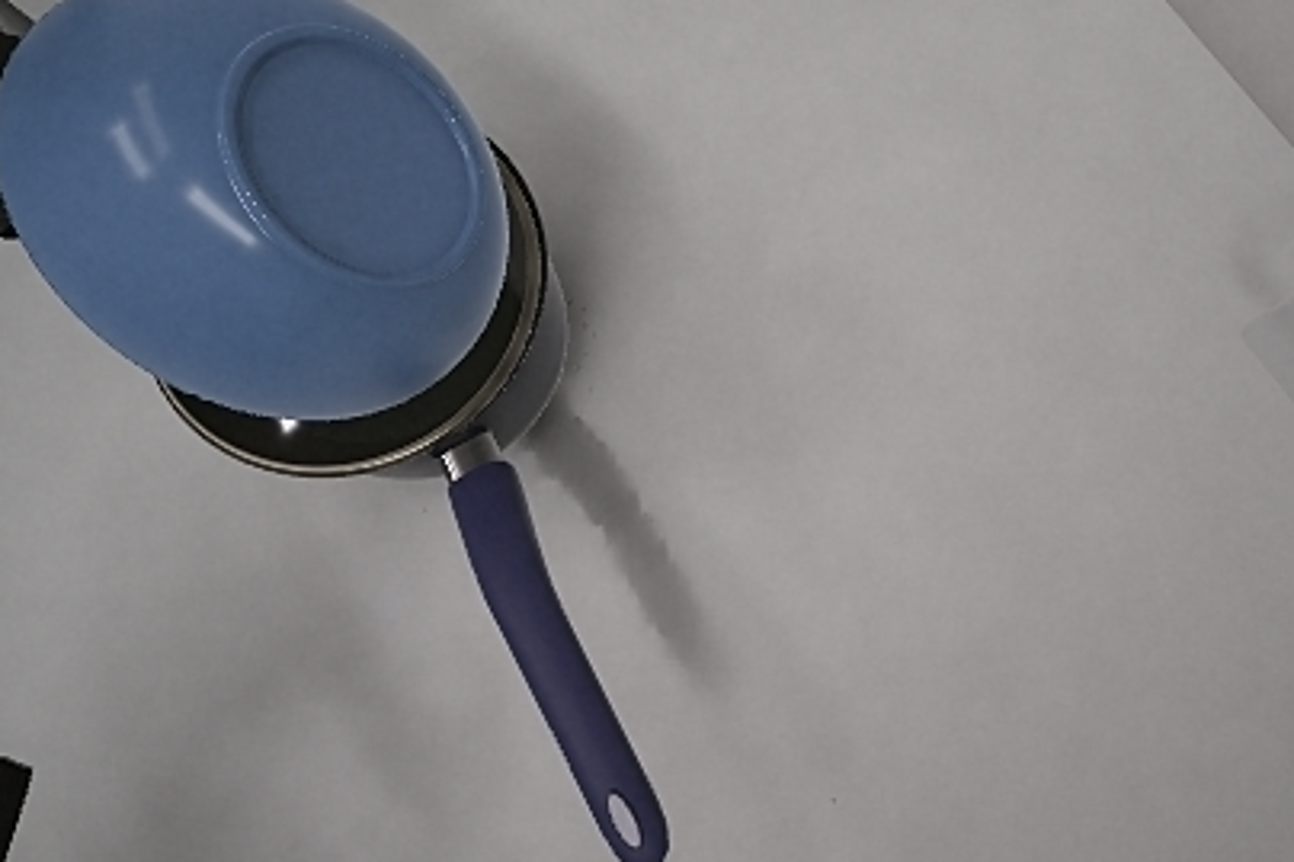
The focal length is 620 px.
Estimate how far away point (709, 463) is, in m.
0.322
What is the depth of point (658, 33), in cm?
36.1
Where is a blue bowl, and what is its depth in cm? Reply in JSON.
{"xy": [241, 261], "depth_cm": 14.1}
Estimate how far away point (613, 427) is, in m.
0.326
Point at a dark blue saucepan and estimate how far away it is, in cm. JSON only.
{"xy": [510, 584], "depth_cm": 22.2}
